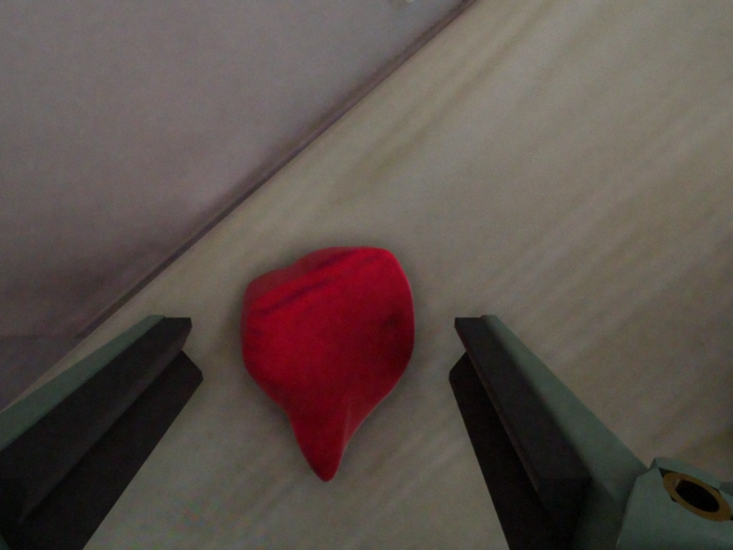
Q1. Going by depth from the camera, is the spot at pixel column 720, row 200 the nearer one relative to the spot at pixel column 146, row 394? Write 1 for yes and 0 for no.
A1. 0

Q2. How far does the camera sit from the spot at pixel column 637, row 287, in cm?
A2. Close to 12.6 cm.

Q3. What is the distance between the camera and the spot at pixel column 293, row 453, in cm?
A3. It's 11.6 cm away.

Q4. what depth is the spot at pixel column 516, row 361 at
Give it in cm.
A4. Looks like 7.3 cm.

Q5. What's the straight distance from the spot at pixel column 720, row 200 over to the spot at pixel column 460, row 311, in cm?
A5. The distance is about 11.4 cm.

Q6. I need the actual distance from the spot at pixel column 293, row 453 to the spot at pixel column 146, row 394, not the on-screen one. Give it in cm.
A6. Looks like 5.6 cm.

